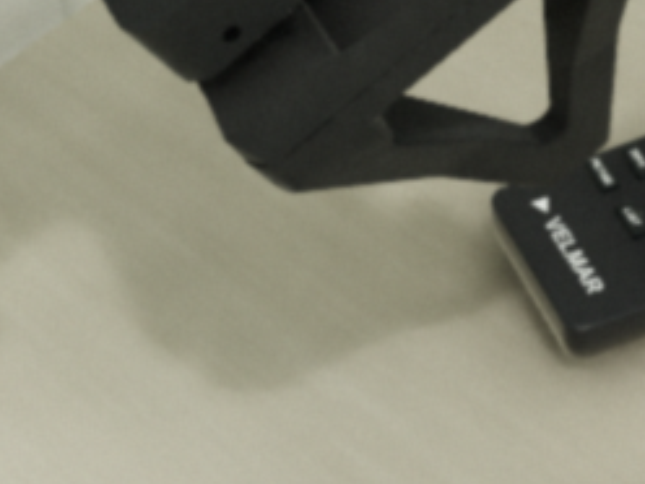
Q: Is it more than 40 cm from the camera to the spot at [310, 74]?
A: No
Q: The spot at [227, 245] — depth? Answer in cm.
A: 37.6 cm
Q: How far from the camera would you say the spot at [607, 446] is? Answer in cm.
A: 32.8 cm
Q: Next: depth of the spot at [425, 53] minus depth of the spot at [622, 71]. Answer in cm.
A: -19.4 cm
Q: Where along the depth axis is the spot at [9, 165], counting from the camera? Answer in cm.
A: 40.1 cm
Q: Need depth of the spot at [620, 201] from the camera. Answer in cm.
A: 34.7 cm
